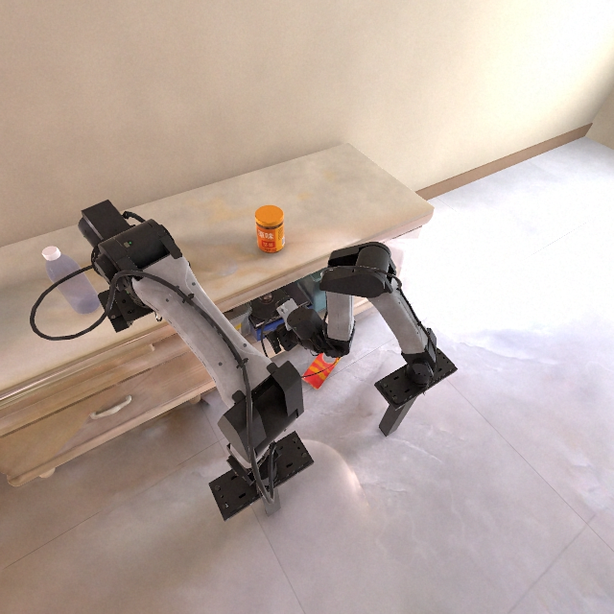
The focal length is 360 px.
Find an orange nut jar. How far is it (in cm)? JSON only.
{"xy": [267, 244], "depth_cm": 99.9}
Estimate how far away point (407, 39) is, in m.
1.274
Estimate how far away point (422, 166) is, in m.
1.815
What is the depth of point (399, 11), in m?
1.187
